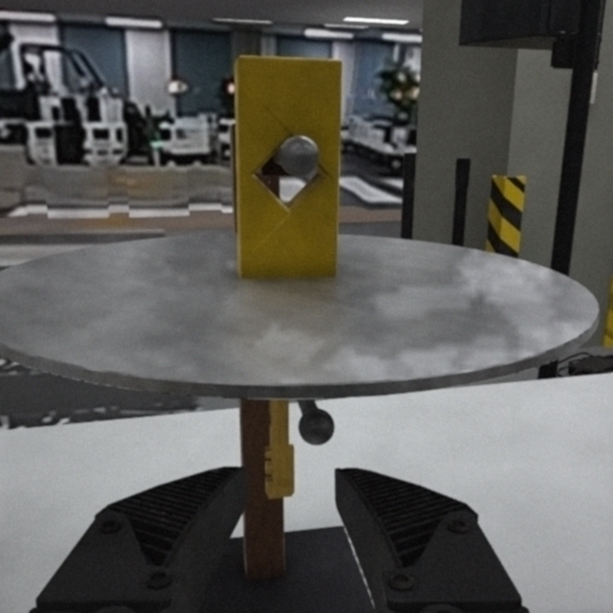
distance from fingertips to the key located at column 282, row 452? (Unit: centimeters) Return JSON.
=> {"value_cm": 4.3}
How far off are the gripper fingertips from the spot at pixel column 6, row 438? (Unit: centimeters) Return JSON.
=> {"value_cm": 44.8}
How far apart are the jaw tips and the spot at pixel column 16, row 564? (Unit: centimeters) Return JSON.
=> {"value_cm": 28.5}
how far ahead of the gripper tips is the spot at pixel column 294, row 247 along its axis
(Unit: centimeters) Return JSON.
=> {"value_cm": 0.6}
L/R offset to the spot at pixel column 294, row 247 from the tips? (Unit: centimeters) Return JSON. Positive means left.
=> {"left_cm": -0.1}
